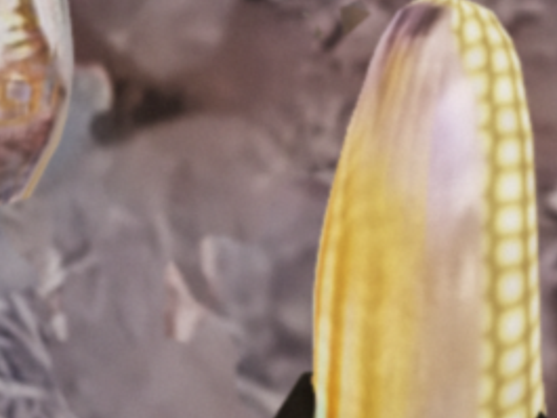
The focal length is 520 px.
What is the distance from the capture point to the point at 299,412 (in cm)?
11.6

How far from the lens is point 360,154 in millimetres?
106

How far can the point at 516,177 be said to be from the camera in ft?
0.311

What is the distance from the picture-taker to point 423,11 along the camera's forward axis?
10.1 cm

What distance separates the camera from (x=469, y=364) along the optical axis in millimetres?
97

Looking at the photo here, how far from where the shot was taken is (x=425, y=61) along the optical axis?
9.5 centimetres

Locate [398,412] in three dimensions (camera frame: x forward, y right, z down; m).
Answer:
(0.102, 0.024, 0.035)

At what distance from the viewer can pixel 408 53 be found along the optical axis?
0.099 meters

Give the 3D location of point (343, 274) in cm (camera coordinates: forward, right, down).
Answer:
(10.9, 1.5, 1.2)

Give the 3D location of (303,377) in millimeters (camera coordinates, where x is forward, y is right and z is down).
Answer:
(127, 8, 35)

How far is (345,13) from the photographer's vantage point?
144mm

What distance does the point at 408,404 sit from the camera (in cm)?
10.1
